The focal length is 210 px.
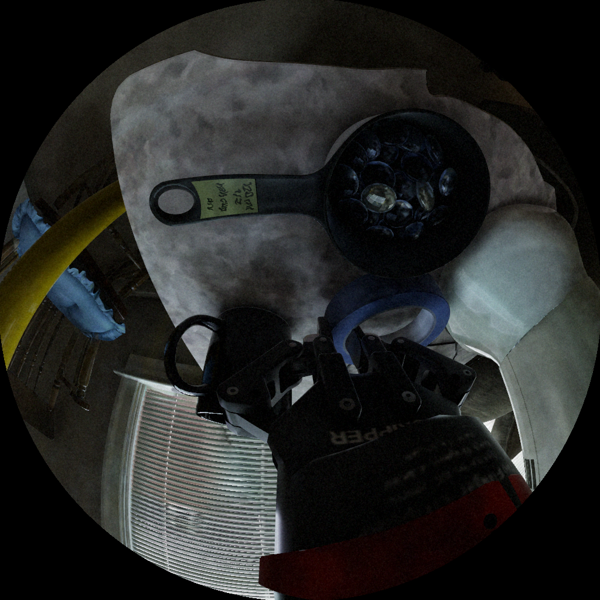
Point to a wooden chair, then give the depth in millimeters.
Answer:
(88,354), 370 millimeters

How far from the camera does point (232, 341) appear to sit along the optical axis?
6.09 inches

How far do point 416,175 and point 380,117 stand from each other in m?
0.04

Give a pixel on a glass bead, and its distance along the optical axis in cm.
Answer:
[429, 200], 8.2 cm

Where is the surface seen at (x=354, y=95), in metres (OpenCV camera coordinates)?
(0.026, -0.099, 0.063)

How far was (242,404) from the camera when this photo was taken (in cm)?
7.3

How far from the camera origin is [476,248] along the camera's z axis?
11.1cm

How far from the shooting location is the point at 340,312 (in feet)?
0.45

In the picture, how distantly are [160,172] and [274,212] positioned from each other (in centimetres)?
8.4

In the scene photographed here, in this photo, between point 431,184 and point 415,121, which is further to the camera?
point 431,184

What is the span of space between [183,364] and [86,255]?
0.49 metres

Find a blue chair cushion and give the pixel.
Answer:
(94, 309)

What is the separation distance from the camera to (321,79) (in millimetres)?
58

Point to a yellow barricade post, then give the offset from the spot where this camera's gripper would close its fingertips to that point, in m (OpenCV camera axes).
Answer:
[73,240], offset (-0.316, -0.098, -0.027)

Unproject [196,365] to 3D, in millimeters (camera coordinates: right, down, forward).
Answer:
(-372, 237, 659)

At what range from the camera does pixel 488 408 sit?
0.27m

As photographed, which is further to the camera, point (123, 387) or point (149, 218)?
point (123, 387)

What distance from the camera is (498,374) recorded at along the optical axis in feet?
0.83

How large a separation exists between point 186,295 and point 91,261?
465 millimetres

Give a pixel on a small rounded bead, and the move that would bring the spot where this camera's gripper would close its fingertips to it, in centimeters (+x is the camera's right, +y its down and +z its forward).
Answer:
(379, 193), offset (0.8, -7.1, -8.7)

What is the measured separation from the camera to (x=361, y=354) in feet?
0.41
